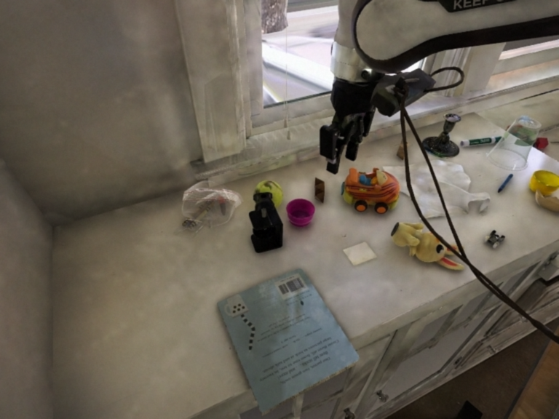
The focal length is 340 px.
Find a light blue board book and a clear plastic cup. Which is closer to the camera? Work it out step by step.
Light blue board book: at (285, 362), depth ≈ 49.7 cm
Clear plastic cup: at (511, 158), depth ≈ 82.5 cm
Compare the depths: 49.7 < 82.5
Answer: light blue board book
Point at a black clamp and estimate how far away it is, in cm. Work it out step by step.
Location: (271, 235)
Edge pixels: (251, 223), (281, 220)
Size in the image = √((281 − 251)² + (223 − 220)²) = 30 px
Physical size ≈ 5.4 cm
Distance from the camera = focal length × physical size / size in the image = 340 × 5.4 / 30 = 61.2 cm
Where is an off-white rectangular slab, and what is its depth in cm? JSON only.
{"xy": [357, 252], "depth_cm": 65.7}
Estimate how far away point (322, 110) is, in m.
0.86
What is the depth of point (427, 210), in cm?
72.9
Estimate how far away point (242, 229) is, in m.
0.70
